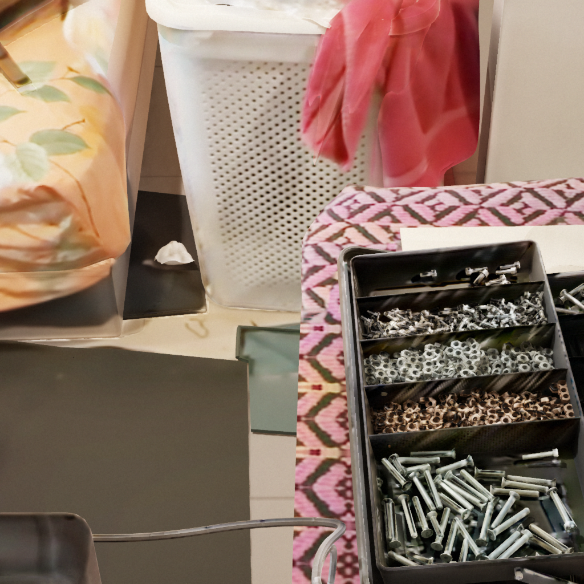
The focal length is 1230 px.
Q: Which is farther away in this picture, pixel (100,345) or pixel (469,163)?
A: pixel (469,163)
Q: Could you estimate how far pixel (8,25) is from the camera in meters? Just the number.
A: 2.15
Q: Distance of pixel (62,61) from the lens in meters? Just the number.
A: 2.11
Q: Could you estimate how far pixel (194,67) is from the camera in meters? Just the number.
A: 1.80
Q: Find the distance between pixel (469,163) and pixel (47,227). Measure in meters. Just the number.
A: 0.93
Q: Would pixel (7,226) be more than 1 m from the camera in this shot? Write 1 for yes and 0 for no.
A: 1
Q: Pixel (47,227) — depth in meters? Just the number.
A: 1.95
